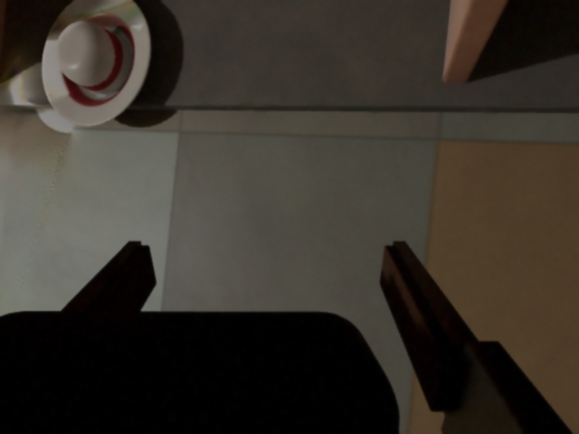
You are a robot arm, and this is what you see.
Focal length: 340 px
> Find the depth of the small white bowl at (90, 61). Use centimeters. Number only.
39.3
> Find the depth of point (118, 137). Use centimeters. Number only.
46.6
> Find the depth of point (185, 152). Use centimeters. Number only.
43.5
